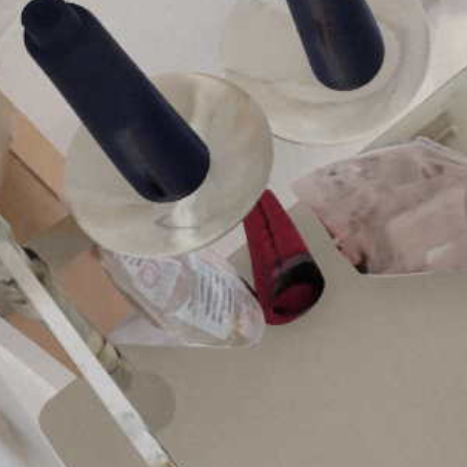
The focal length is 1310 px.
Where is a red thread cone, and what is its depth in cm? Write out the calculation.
Pixel: (272, 236)
Edge pixels: (251, 263), (306, 246)
Size in pixels = √((306 - 251)² + (263 - 246)²) = 58 px
Real size ≈ 4.3 cm
Depth = focal length × real size / size in pixels = 1310 × 4.3 / 58 = 97.1 cm
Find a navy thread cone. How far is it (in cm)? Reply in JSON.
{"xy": [67, 51], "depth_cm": 61.9}
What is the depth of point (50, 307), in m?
0.655
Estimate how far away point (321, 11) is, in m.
0.677
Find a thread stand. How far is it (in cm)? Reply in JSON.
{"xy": [258, 30], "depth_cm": 76.8}
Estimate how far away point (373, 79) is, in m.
0.754
